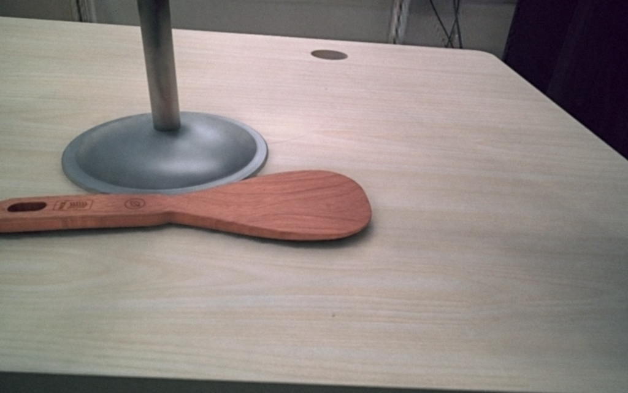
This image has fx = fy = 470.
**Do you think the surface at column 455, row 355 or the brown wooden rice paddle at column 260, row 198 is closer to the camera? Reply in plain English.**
Of the two, the surface at column 455, row 355 and the brown wooden rice paddle at column 260, row 198, the one nearest the camera is the surface at column 455, row 355.

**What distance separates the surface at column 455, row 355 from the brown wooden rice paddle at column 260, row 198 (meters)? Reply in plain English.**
The brown wooden rice paddle at column 260, row 198 lies at a distance from the surface at column 455, row 355 of about 0.147 m.

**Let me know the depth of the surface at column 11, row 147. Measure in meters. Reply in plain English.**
The z-distance from the camera to the surface at column 11, row 147 is 0.348 m.

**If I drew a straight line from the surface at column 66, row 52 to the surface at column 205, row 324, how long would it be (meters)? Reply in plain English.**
From the surface at column 66, row 52 to the surface at column 205, row 324 it is 0.481 m.

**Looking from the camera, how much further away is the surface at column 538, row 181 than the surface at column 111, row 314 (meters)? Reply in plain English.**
Behind the surface at column 111, row 314, at a greater camera distance, sits the surface at column 538, row 181, by 0.145 m.

